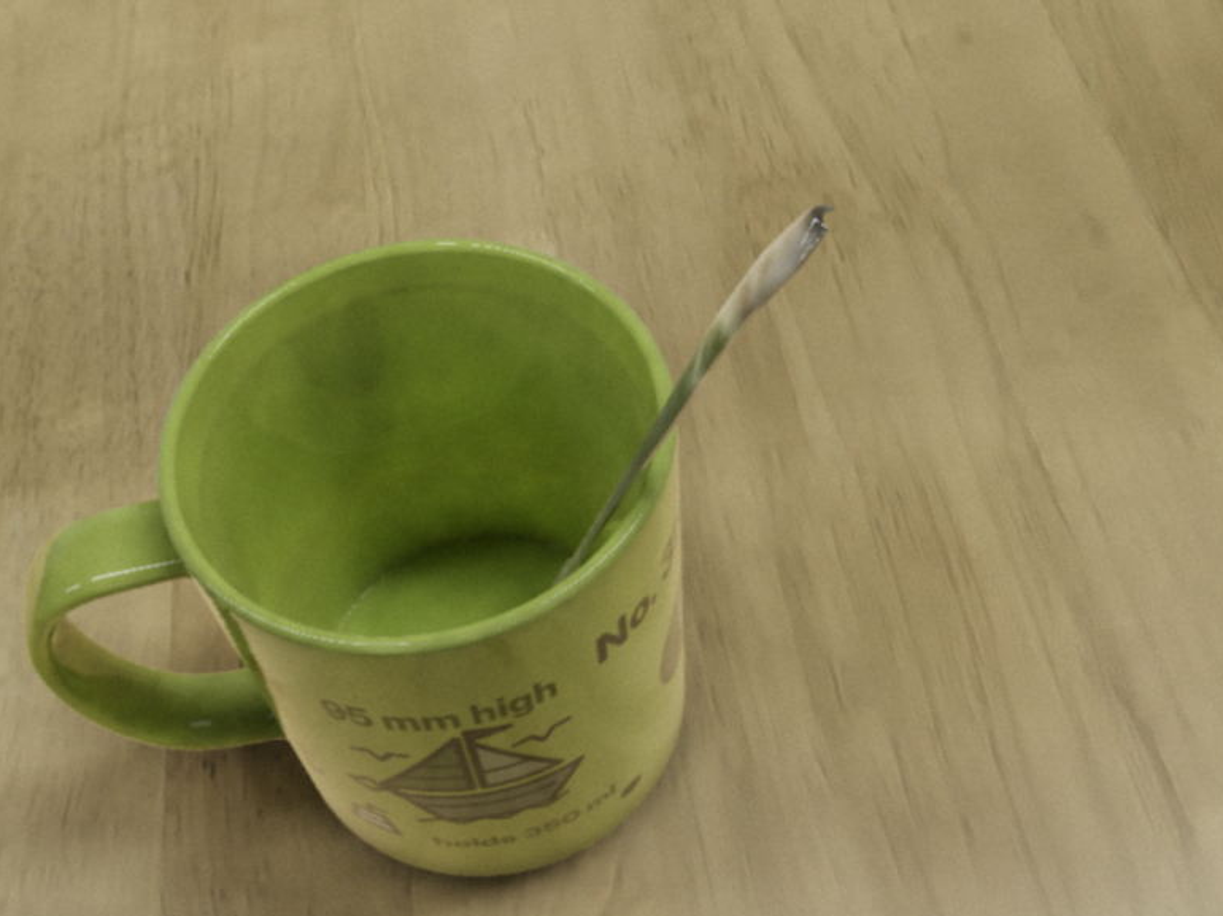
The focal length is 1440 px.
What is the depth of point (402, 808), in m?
0.26
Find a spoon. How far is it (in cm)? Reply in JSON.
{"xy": [802, 243], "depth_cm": 16.3}
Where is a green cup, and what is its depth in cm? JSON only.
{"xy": [375, 565], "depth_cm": 32.1}
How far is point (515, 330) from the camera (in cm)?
26.8
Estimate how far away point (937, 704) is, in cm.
29.9
